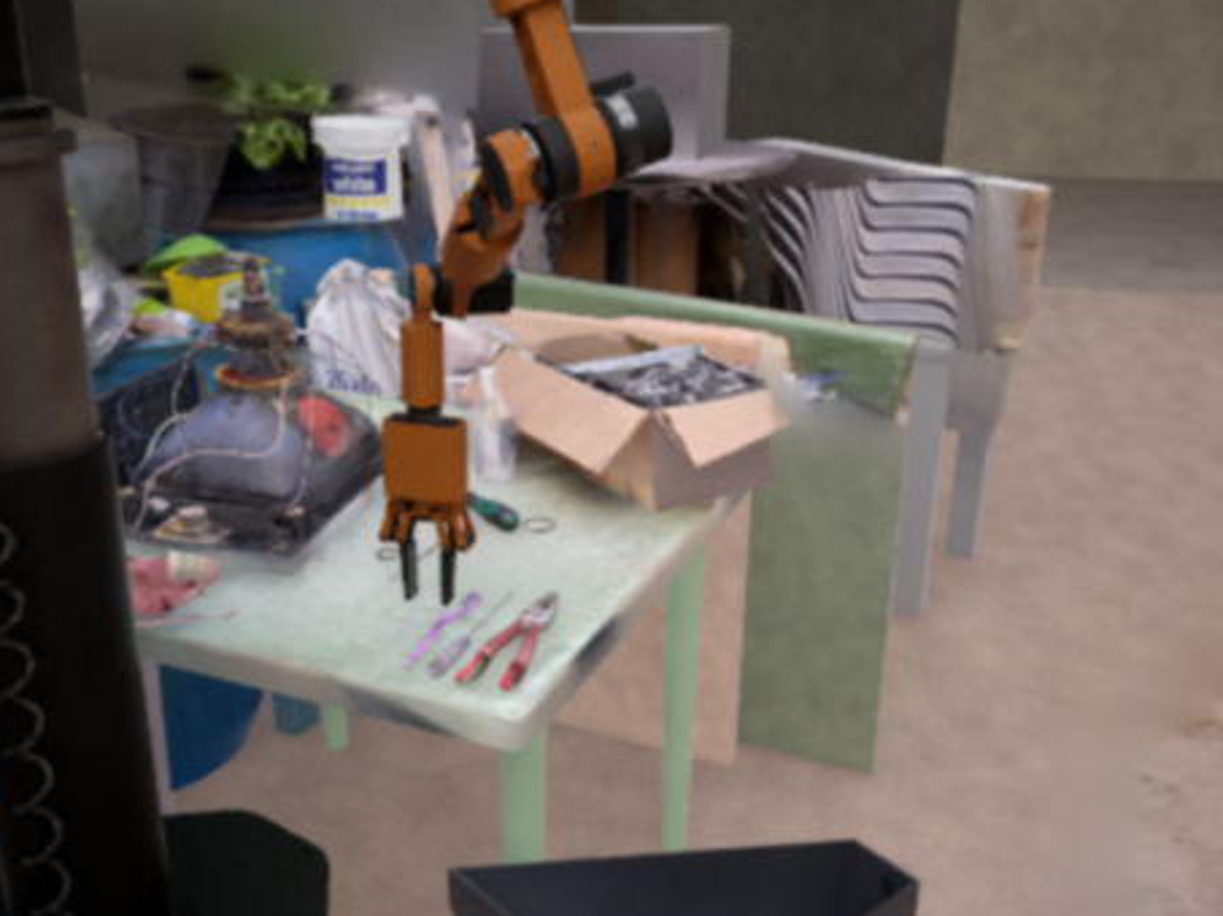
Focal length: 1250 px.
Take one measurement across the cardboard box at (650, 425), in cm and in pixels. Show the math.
Actual size ≈ 46.9 cm
Opposite edges: (491, 358), (771, 477)
Size in pixels = √((771 - 491)² + (477 - 358)²) = 304 px
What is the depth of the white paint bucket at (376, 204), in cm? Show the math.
Actual size ≈ 23.6 cm
Opposite edges: (357, 231), (360, 116)
Size in pixels = √((360 - 357)² + (231 - 116)²) = 115 px
Depth = focal length × actual size / size in pixels = 1250 × 23.6 / 115 = 256.5 cm
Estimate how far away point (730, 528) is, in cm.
219.8
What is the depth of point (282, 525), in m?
1.56
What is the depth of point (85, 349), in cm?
108.0
